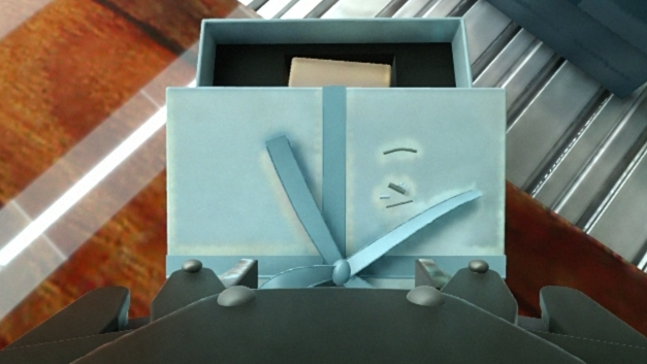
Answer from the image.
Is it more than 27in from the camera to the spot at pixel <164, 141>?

no

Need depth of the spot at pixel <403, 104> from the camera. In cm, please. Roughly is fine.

about 18cm

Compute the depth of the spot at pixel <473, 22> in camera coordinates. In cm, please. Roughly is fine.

about 31cm

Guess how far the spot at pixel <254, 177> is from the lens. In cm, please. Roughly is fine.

about 18cm

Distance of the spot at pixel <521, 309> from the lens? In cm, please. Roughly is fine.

about 25cm

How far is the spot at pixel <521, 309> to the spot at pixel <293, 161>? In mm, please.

about 175mm

